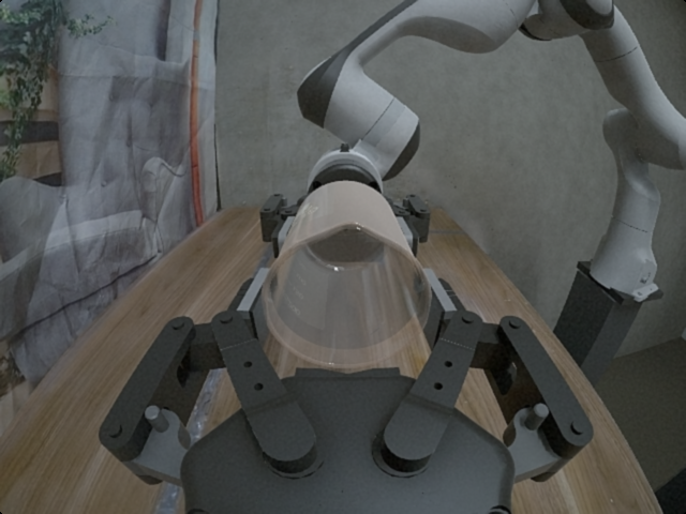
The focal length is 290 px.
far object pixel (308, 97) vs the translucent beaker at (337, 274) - pixel (308, 97)
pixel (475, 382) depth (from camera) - 295mm
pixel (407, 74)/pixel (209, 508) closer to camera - pixel (209, 508)
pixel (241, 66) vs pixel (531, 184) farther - pixel (531, 184)
